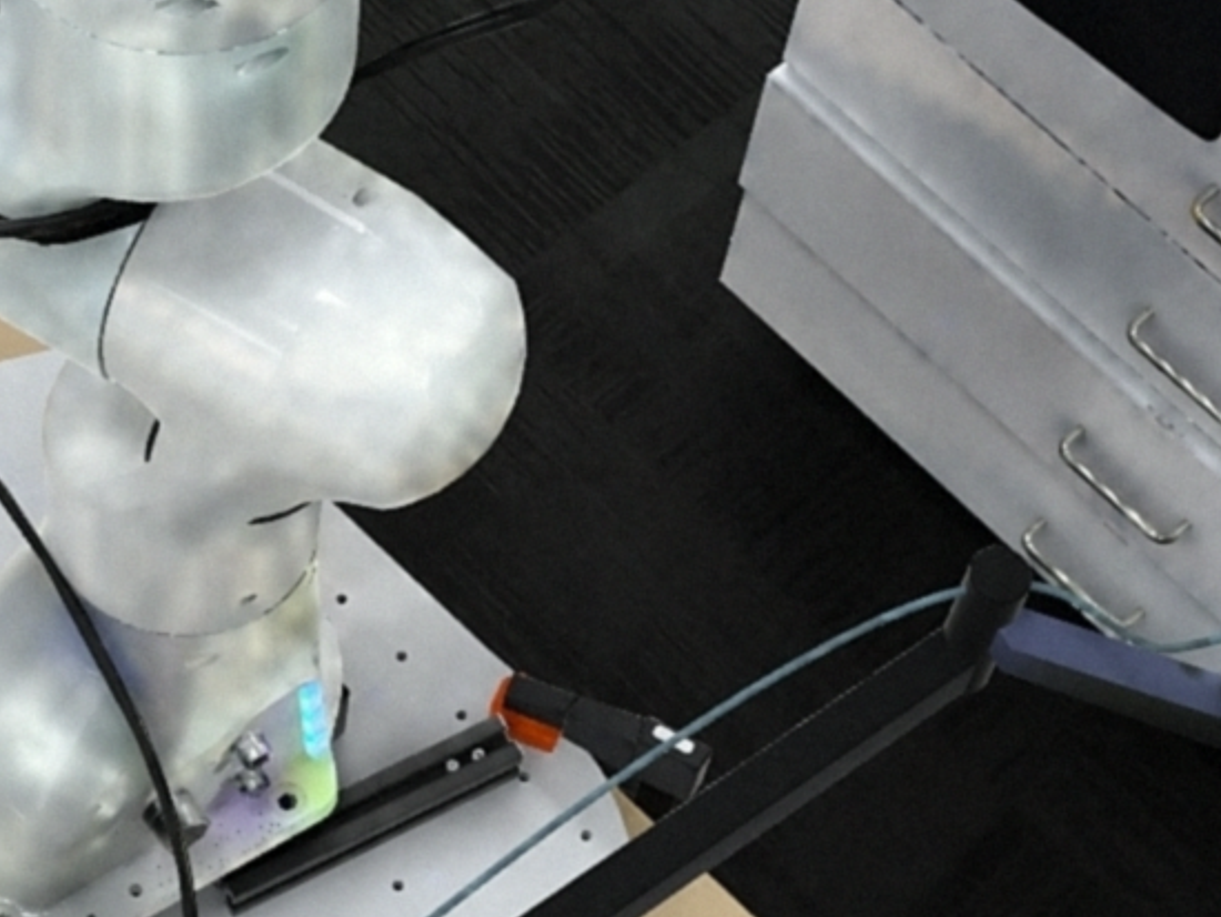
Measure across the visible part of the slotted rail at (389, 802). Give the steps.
Physical size ≈ 15.1 cm
Endpoints: (220, 887), (512, 741)
Apparent size = √((512 - 220)² + (887 - 741)²) = 326 px
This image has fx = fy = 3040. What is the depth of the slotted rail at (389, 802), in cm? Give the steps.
Distance = focal length × physical size / apparent size = 3040 × 15.1 / 326 = 140.8 cm
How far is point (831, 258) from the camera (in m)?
2.247
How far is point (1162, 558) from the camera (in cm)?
216.4
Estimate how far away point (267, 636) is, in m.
1.249
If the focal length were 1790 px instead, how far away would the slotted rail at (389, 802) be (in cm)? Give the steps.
Distance = focal length × physical size / apparent size = 1790 × 15.1 / 326 = 82.9 cm
